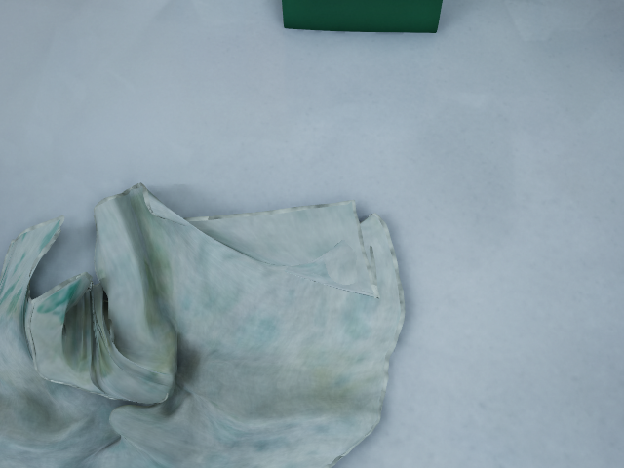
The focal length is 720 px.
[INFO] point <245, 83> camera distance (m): 0.51
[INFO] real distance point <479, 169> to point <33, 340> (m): 0.29
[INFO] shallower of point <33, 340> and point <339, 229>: point <33, 340>
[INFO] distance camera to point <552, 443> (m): 0.38
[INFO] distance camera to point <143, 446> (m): 0.35
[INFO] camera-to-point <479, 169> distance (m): 0.47
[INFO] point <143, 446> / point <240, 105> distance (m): 0.25
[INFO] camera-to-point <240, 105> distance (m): 0.50
